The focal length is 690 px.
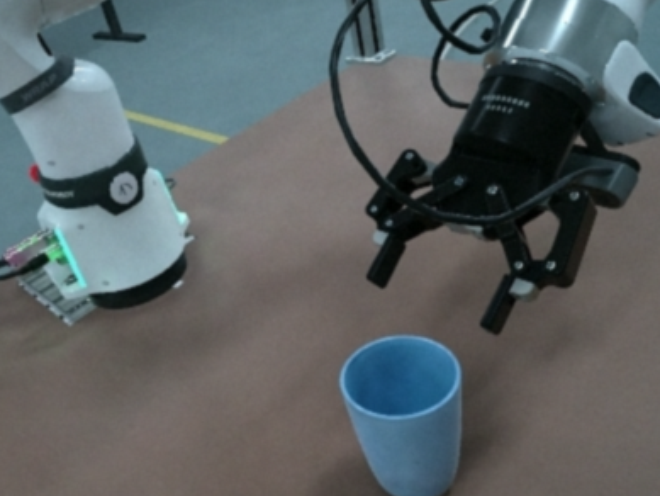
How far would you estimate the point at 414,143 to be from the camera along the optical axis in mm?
987

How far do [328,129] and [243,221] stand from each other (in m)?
0.257

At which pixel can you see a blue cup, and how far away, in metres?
(402,449), 0.460 metres

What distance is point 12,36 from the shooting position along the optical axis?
610 millimetres

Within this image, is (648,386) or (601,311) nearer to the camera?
(648,386)

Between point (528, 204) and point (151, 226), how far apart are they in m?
0.450

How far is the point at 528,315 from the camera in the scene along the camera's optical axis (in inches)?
25.99

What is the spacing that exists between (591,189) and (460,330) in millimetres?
175

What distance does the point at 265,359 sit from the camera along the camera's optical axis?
0.669m

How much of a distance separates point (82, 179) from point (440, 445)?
0.452 metres

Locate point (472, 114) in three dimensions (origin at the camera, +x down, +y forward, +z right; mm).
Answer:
(-91, 508, 95)

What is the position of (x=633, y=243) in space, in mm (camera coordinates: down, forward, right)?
(-2, 720, 285)

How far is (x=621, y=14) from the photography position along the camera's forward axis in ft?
1.625

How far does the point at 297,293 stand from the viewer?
750 millimetres

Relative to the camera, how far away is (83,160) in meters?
0.695

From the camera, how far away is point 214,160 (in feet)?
3.535

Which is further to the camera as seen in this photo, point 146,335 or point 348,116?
point 348,116

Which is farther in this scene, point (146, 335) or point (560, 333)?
point (146, 335)
